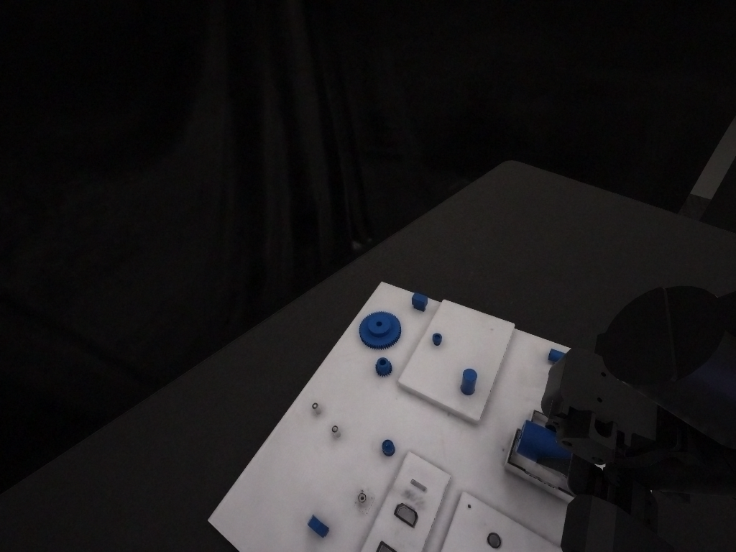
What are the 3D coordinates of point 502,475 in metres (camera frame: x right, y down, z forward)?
(0.143, 0.212, 0.357)

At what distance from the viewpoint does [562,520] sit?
0.326m

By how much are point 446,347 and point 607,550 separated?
0.268 metres

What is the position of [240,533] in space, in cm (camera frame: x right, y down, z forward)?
(-13.4, 27.1, 35.3)

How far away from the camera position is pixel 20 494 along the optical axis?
417 millimetres

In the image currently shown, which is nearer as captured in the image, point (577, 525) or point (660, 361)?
point (660, 361)

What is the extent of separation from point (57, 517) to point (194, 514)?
170 millimetres

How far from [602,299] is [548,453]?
0.290 meters

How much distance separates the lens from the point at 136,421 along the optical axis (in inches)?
18.24

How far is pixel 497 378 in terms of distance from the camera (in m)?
0.430

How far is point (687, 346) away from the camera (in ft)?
0.487

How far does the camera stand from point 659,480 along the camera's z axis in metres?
0.214

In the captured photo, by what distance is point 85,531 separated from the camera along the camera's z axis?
1.246 feet

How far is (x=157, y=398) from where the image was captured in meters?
0.484

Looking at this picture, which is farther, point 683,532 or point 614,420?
point 683,532

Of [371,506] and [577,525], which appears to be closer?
[577,525]

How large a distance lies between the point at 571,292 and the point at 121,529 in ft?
2.153
